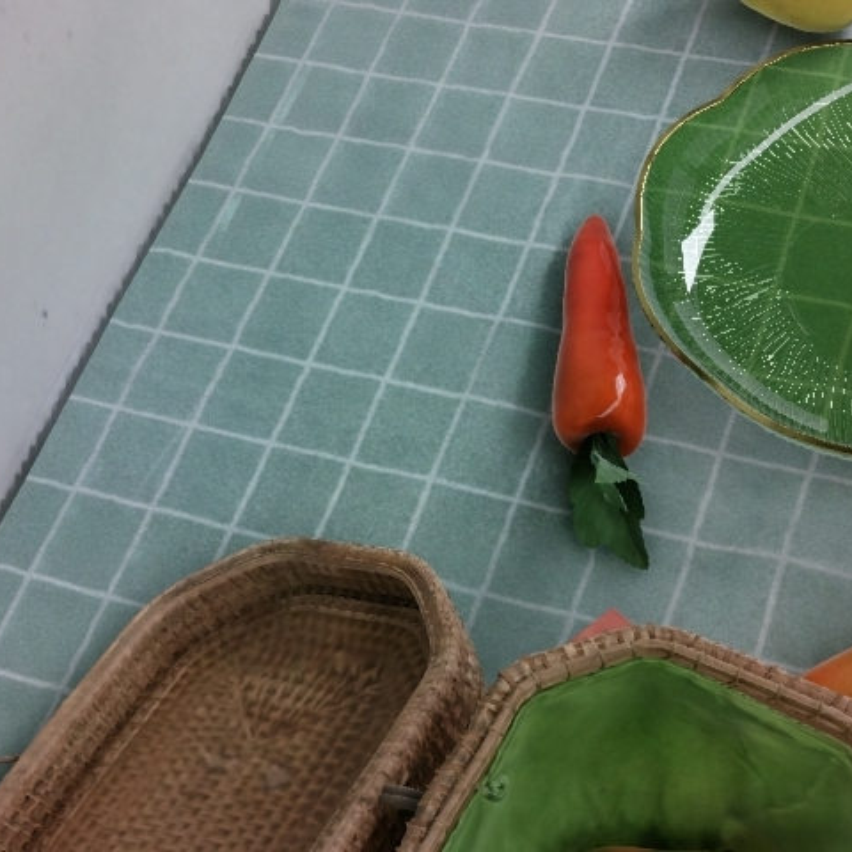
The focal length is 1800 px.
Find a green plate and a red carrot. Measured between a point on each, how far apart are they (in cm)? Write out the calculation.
Green plate: at (840, 165), depth ≈ 86.8 cm
Red carrot: at (591, 348), depth ≈ 78.6 cm
Difference across the image ≈ 15.9 cm
Depth difference = 86.8 − 78.6 = 8.2 cm
Straight-line distance = √(difference across the image² + depth difference²) = √(15.9² + 8.2²) = 17.9 cm
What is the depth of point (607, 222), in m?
0.873
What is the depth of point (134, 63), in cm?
87.5
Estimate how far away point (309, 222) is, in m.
0.900
